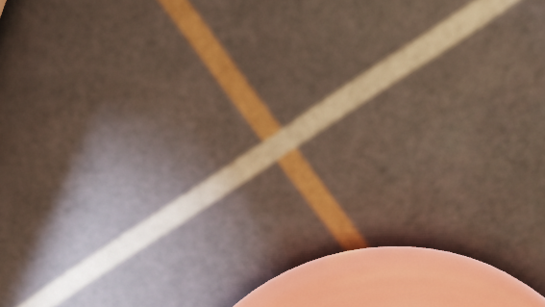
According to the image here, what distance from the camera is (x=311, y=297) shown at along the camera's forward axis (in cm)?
9.9

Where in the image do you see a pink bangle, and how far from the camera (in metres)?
(413, 273), 0.100 metres

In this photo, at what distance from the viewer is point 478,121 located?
4.27 inches

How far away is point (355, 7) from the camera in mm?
104

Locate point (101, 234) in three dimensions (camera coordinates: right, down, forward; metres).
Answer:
(-0.029, 0.014, 0.111)

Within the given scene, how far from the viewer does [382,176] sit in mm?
110

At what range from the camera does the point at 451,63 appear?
0.106m

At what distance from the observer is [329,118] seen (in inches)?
4.24

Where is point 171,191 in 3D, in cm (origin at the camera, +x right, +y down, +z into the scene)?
(-1.7, 0.6, 11.0)

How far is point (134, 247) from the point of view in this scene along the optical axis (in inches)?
4.39

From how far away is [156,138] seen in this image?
107 millimetres
